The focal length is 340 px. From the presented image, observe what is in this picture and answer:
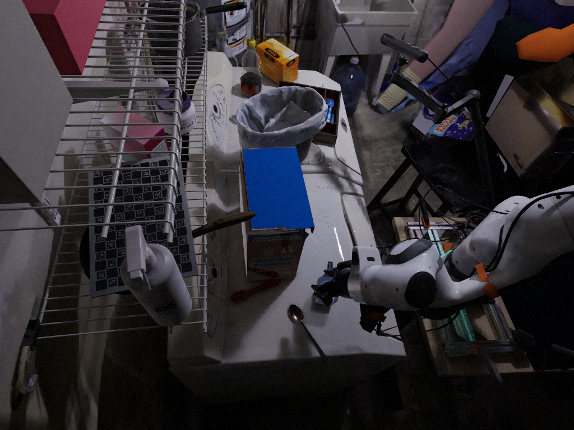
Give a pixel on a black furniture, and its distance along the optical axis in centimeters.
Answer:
(438,168), 175.6 centimeters

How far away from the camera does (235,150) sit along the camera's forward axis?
1362 millimetres

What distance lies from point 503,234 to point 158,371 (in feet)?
4.98

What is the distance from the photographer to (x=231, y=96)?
155.4 centimetres

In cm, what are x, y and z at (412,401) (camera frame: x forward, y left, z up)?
(172.2, -63.5, -94.7)

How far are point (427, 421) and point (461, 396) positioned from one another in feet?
0.78

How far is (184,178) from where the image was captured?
94.48 inches

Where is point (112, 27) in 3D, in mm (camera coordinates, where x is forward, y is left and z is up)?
(1195, 612, 661)

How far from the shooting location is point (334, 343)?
0.98 m

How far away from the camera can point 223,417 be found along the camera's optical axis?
5.288 feet

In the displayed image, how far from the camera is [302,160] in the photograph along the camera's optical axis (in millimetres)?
1338

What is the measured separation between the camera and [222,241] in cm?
110.2

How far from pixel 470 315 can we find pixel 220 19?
5.442 feet

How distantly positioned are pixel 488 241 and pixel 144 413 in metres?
1.35

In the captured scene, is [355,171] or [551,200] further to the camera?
[355,171]

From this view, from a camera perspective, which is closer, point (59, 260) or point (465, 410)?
point (59, 260)

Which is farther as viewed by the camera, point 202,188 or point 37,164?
point 202,188

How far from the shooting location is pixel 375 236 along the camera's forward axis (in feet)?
7.44
